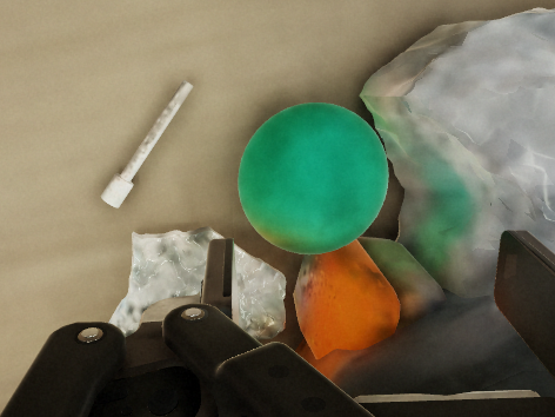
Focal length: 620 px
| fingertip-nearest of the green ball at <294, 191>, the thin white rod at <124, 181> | the green ball |
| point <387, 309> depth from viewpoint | 23.3 centimeters |
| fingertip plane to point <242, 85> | 9.0 centimeters |
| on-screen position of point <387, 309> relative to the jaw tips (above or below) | below |
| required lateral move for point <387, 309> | right |
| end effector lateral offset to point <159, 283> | left by 6.7 centimeters |
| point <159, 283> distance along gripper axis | 6.5 centimeters |
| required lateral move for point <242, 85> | left |
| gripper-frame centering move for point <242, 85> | left by 3.3 centimeters, up by 3.2 centimeters |
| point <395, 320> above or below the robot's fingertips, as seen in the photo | below |
